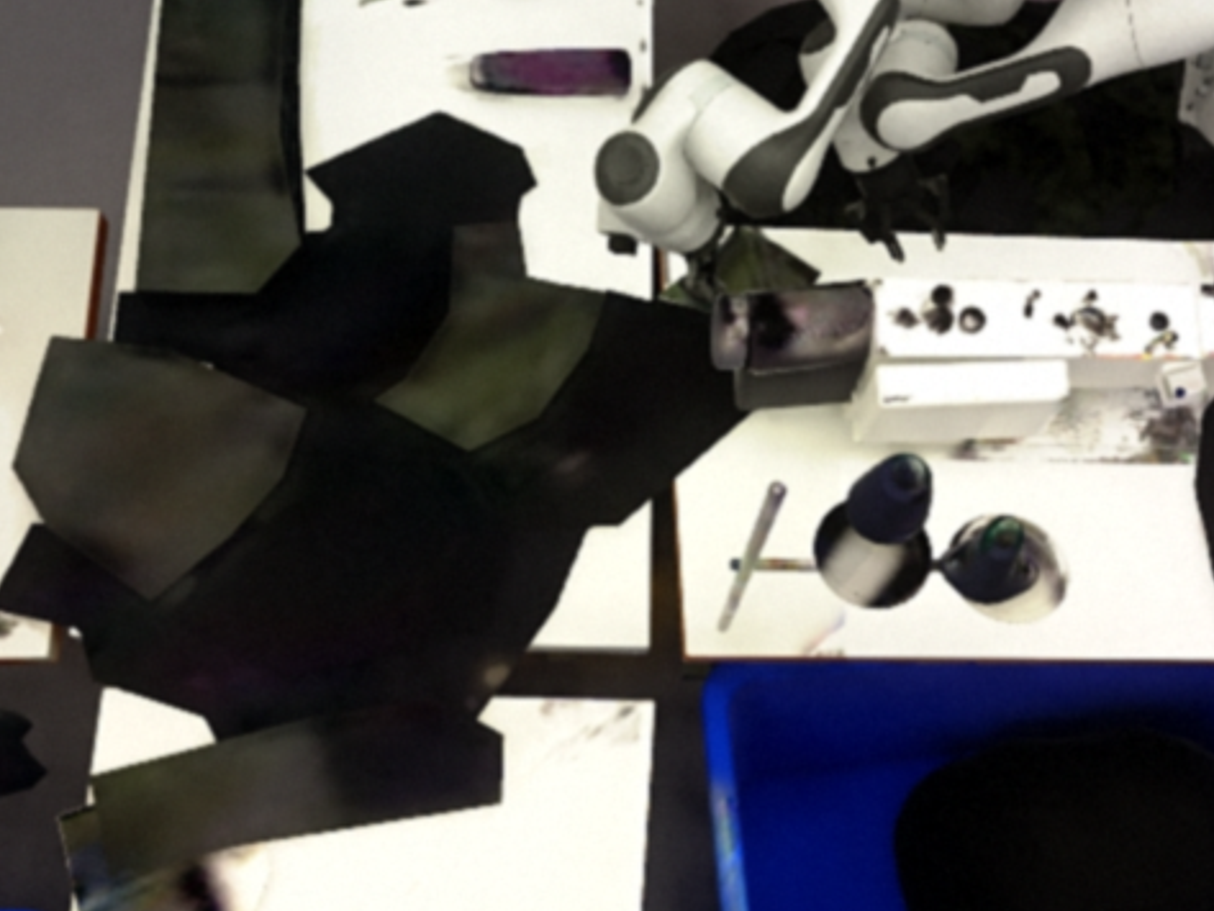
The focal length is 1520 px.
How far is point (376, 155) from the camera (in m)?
2.16
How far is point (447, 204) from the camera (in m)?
2.15
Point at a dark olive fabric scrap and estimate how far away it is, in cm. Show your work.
Pixel: (496, 352)
Edge pixels: (450, 441), (527, 274)
Span in the image = sqrt((527 - 450)^2 + (441 - 274)^2) = 184 px
Physical span ≈ 26.2 cm
Distance = focal length * physical span / span in the image = 1520 * 26.2 / 184 = 216.4 cm
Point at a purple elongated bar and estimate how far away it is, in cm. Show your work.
Pixel: (542, 65)
Edge pixels: (470, 73), (630, 73)
Span in the image = 630 - 470 = 160 px
Physical span ≈ 23.0 cm
Distance = focal length * physical span / span in the image = 1520 * 23.0 / 160 = 218.5 cm
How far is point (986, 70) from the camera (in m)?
1.69
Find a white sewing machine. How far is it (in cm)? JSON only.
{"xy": [1079, 357], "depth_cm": 188.2}
